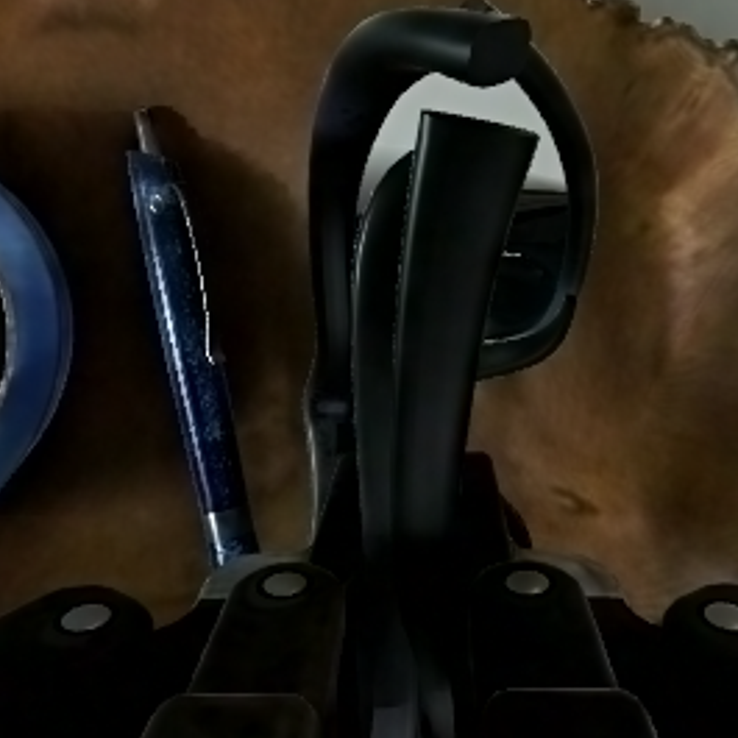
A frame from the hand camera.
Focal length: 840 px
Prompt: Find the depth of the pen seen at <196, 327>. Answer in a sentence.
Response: The pen seen at <196, 327> lies at roughly 0.19 m from the camera.

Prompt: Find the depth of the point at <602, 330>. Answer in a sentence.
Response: The point at <602, 330> lies at roughly 0.19 m from the camera.

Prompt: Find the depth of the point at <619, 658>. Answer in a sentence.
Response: The point at <619, 658> lies at roughly 0.09 m from the camera.

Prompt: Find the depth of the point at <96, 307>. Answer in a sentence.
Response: The point at <96, 307> lies at roughly 0.21 m from the camera.

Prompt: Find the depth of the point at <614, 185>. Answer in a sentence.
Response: The point at <614, 185> lies at roughly 0.18 m from the camera.

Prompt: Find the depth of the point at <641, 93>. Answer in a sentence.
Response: The point at <641, 93> lies at roughly 0.17 m from the camera.

